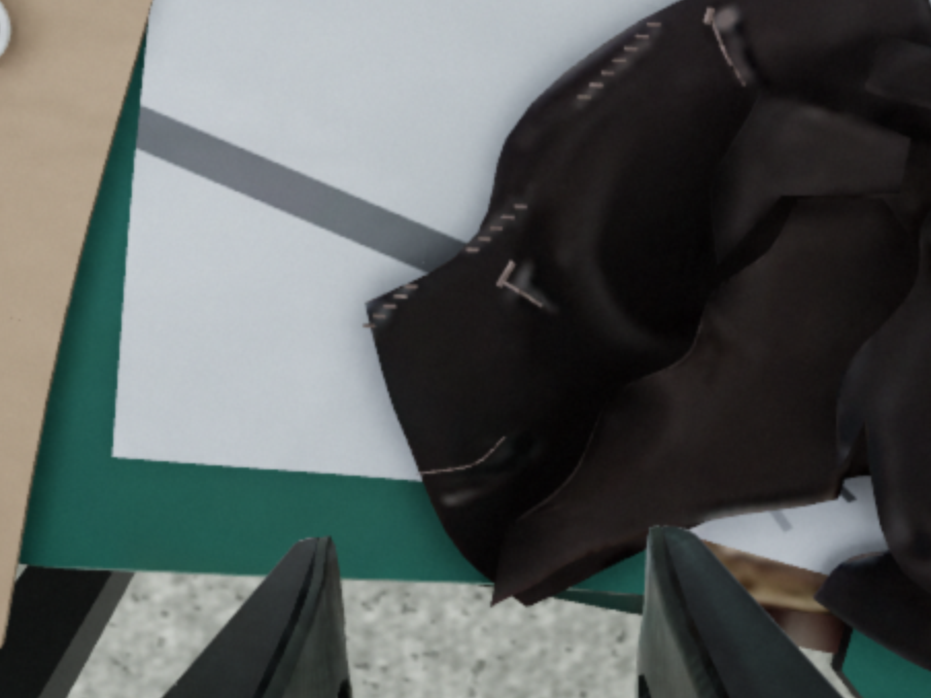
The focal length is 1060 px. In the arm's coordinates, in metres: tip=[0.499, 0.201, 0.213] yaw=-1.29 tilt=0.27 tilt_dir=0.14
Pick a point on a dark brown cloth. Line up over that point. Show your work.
Dark brown cloth: pixel (561, 375)
Spot straight below the gripper: (454, 209)
Error right in the image ≈ 0.027 m
Error up in the image ≈ -0.043 m
Image right, in the arm's axes = (cos(yaw), sin(yaw)) = (cos(-1.29), sin(-1.29)) = (0.277, -0.961)
Image up, in the arm's axes = (-sin(yaw), cos(yaw)) = (0.961, 0.277)
Move = error right × image right + error up × image up = 0.027 × (0.277, -0.961) + (-0.043) × (0.961, 0.277) = (-0.034, -0.038) m
New position = tip + move = (0.499, 0.201) + (-0.034, -0.038) = (0.465, 0.163) m
Distance to move = √((-0.034)² + (-0.038)²) = 0.051 m
Already lined up (within 0.02 m)? 0.051 ≥ 0.02, so no
